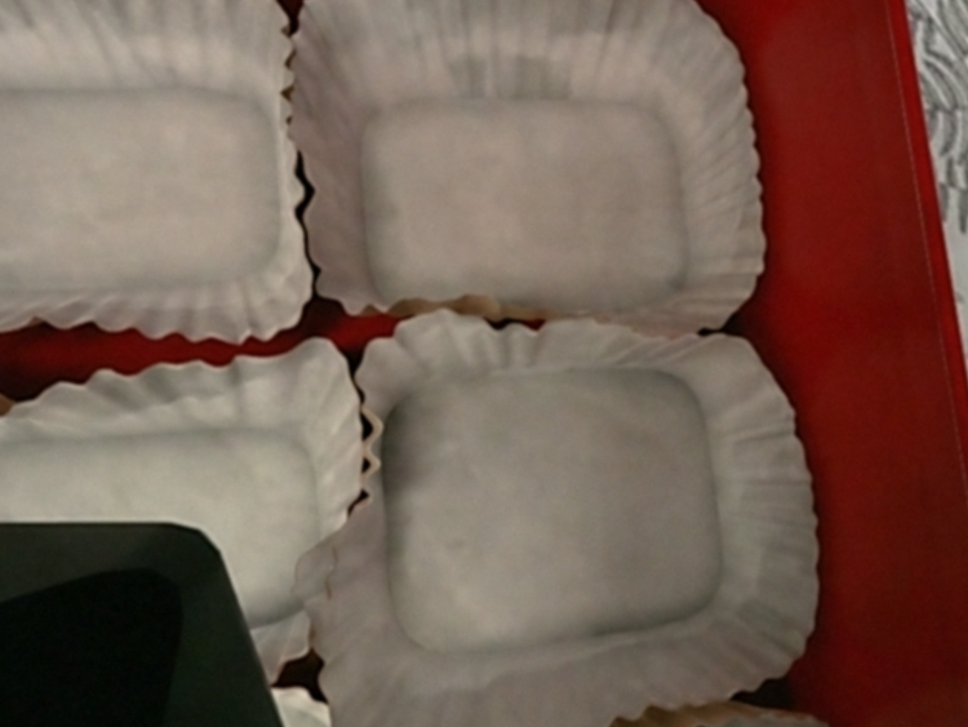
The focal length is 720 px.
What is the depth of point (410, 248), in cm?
14.1
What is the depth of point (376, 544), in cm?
12.9
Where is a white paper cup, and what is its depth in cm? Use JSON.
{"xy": [565, 196], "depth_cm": 14.9}
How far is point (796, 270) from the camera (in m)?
0.127
